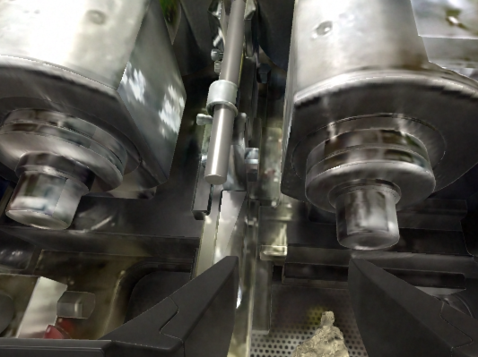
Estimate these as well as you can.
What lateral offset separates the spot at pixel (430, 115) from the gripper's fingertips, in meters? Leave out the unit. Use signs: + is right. 0.064
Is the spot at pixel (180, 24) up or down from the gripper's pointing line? up
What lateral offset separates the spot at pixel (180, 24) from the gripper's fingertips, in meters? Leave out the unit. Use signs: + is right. -0.084
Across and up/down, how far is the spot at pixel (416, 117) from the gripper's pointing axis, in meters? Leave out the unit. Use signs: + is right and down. 0.059, -0.048
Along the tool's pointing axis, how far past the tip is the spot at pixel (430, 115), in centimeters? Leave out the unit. 5.3
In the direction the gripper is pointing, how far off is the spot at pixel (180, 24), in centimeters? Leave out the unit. 19.4
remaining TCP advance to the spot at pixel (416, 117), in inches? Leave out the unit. 2.1
